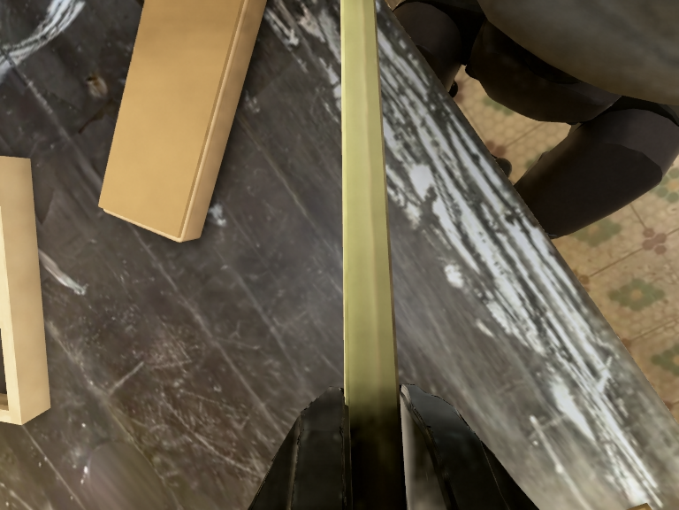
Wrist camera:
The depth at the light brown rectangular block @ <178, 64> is 228 mm.
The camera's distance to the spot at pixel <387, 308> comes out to 79 mm.
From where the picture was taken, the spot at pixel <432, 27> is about 367 mm away.
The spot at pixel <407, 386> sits 82 mm from the camera.
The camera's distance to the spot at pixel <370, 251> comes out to 84 mm.
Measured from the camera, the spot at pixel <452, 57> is 382 mm away.
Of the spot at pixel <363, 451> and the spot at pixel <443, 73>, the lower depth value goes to the spot at pixel <363, 451>.
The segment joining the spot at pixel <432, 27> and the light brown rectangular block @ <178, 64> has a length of 256 mm.
